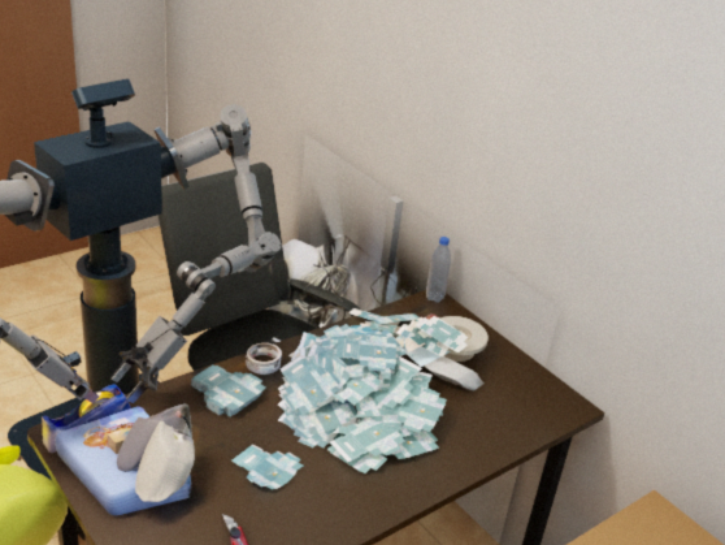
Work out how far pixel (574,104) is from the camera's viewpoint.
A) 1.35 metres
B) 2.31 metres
B
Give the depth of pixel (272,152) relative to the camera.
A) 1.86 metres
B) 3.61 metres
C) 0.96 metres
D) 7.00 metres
B
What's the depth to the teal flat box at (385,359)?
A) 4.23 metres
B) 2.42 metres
B
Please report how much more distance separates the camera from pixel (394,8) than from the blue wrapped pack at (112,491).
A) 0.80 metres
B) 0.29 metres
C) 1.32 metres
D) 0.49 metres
A
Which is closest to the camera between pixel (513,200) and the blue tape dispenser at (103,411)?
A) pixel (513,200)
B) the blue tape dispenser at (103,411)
B
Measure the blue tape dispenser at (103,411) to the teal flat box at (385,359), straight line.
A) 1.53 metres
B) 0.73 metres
B
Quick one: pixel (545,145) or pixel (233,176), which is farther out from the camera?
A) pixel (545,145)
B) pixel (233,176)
B
